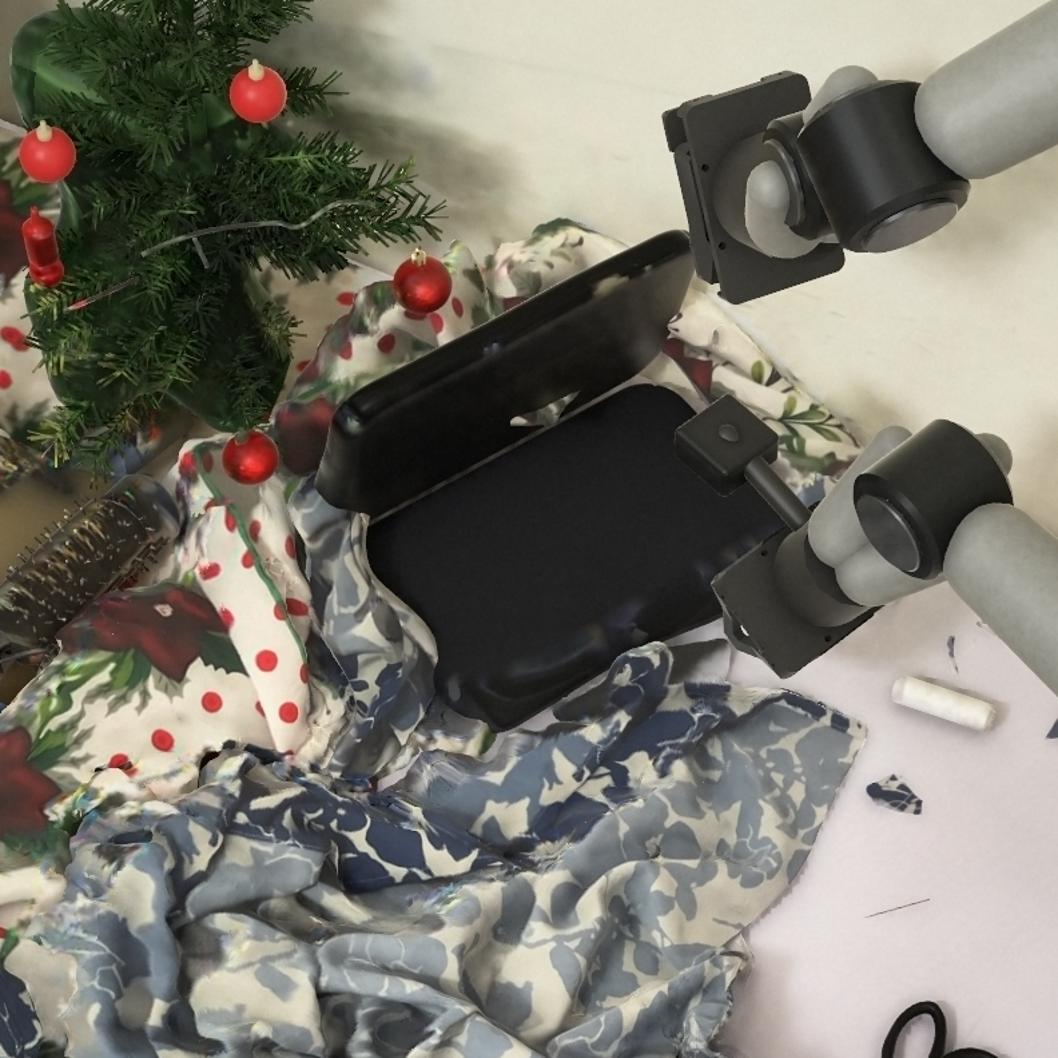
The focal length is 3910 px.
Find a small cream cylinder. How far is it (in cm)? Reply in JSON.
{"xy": [905, 684], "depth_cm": 218.8}
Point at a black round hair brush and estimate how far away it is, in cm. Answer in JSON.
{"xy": [71, 561], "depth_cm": 213.6}
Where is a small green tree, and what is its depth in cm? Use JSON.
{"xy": [130, 302], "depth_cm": 219.2}
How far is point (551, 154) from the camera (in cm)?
222.4
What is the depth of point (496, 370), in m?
2.150
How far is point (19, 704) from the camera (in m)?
2.091
